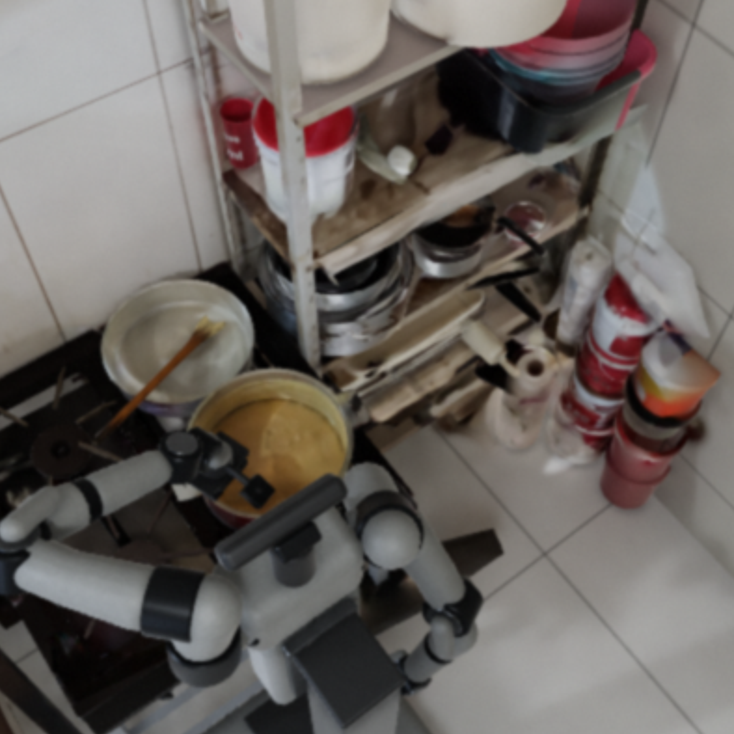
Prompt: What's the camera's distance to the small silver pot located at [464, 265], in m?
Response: 2.29 metres.

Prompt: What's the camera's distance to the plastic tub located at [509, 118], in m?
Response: 1.97 metres.

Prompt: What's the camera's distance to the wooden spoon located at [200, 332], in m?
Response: 2.12 metres.

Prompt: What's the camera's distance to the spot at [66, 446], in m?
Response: 2.08 metres.

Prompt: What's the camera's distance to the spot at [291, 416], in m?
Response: 2.00 metres.

